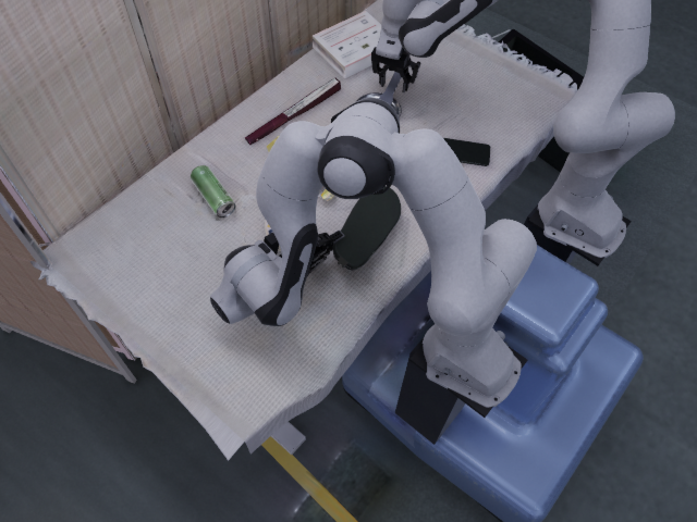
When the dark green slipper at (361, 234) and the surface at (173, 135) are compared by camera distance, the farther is the surface at (173, 135).
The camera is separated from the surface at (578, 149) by 4 ft.
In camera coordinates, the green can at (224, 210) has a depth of 5 ft.
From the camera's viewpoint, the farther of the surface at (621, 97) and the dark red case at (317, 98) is the dark red case at (317, 98).
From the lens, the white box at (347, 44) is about 6 ft away.
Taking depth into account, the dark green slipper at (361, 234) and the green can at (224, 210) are 1 ft apart.
